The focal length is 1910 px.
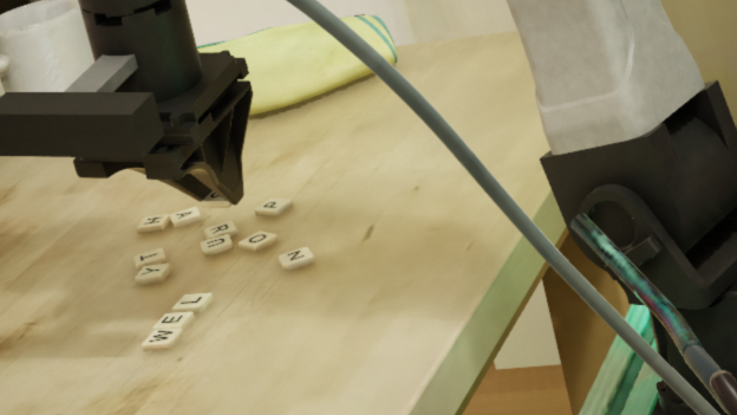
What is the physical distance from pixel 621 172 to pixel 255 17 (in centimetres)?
224.9

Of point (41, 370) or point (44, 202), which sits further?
point (44, 202)

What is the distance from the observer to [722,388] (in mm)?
645

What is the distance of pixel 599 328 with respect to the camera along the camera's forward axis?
1460 mm

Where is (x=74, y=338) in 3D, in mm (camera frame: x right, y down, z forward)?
(-173, 77, 1126)

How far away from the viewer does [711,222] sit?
34.37 inches

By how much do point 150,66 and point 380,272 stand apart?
7.25 inches

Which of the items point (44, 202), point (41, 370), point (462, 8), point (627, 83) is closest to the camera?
point (627, 83)

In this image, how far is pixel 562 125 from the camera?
0.861m

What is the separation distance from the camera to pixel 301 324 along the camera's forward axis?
41.98 inches

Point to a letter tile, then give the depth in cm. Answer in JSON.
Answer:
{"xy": [181, 220], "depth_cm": 125.9}

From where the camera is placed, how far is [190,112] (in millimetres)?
1029

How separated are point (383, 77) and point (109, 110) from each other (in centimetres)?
54.6

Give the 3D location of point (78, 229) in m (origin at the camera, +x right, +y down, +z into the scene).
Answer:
(-0.198, 0.015, 1.305)

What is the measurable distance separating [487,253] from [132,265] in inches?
9.82

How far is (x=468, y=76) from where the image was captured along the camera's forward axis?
1.416 meters

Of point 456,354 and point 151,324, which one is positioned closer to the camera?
point 456,354

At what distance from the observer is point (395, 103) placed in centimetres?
139.7
